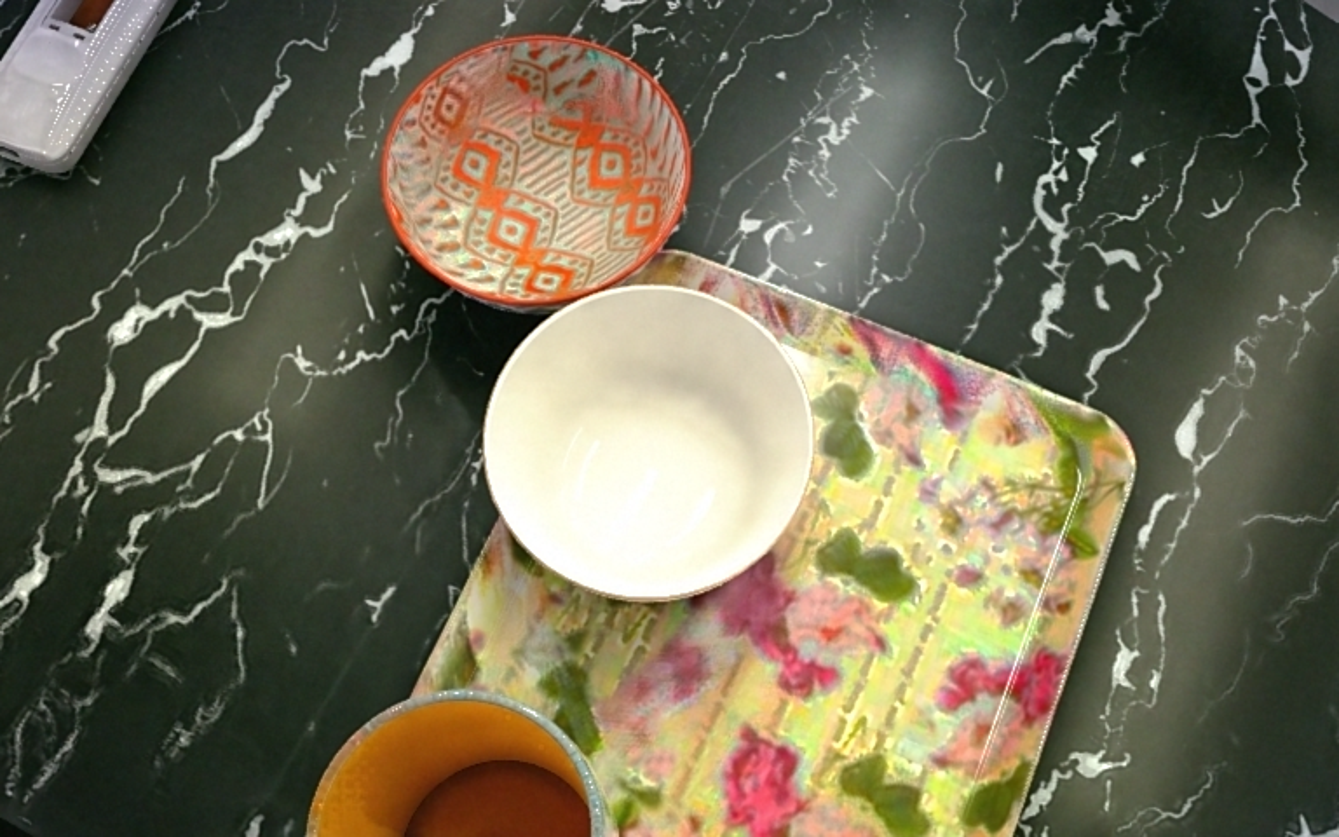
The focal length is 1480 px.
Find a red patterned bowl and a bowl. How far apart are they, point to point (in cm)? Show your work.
Red patterned bowl: pixel (539, 149), depth ~ 61.4 cm
Bowl: pixel (616, 424), depth ~ 57.2 cm
Offset in the image plane ~ 11.9 cm
Depth offset = 61.4 - 57.2 = 4.2 cm
Total distance = sqrt(offset in the image plane**2 + depth offset**2) = sqrt(11.9**2 + 4.2**2) = 12.6 cm
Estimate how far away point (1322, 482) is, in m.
0.577
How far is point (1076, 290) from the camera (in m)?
0.607
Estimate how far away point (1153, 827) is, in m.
0.533
